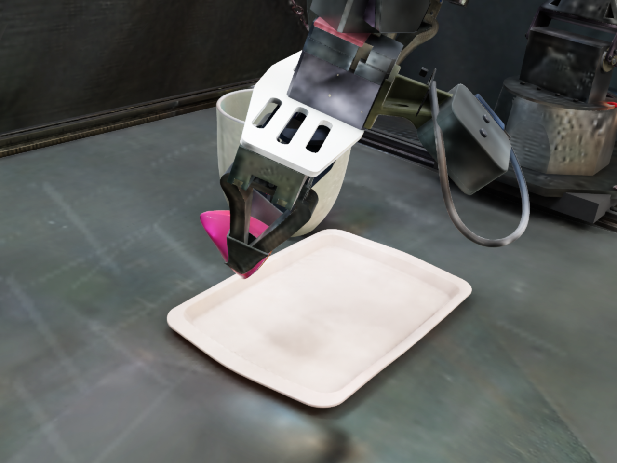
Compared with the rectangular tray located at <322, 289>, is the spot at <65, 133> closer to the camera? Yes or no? No
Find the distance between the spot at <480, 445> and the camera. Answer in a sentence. The spot at <480, 445> sits 0.451m from the camera.
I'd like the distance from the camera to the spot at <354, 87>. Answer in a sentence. The distance from the camera to the spot at <354, 87> is 0.395m.
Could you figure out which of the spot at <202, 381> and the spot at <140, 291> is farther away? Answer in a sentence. Given the spot at <202, 381> and the spot at <140, 291>, the farther one from the lens is the spot at <140, 291>.
